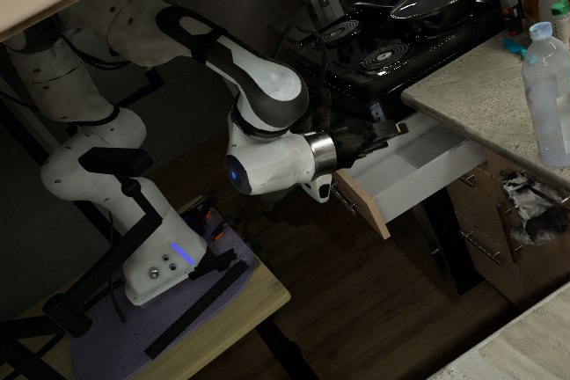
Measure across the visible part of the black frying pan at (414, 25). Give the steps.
Physical size ≈ 22.0 cm
Edge pixels: (399, 28), (473, 8)
Size in pixels = √((473 - 399)² + (28 - 8)²) = 77 px
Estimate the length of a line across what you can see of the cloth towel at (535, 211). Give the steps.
Physical size ≈ 14.6 cm
Edge pixels: (528, 176), (543, 245)
Size in pixels = √((543 - 528)² + (245 - 176)²) = 71 px
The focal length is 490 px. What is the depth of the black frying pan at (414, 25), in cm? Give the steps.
Depth = focal length · physical size / size in pixels = 490 · 22.0 / 77 = 140.0 cm
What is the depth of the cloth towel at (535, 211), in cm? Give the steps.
Depth = focal length · physical size / size in pixels = 490 · 14.6 / 71 = 100.8 cm
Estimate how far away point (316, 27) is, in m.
2.248
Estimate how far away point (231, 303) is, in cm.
105.1
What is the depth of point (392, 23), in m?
1.702
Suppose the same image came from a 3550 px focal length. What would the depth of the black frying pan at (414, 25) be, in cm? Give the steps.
Depth = focal length · physical size / size in pixels = 3550 · 22.0 / 77 = 1014.3 cm
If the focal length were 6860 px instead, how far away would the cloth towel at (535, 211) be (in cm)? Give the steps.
Depth = focal length · physical size / size in pixels = 6860 · 14.6 / 71 = 1410.6 cm
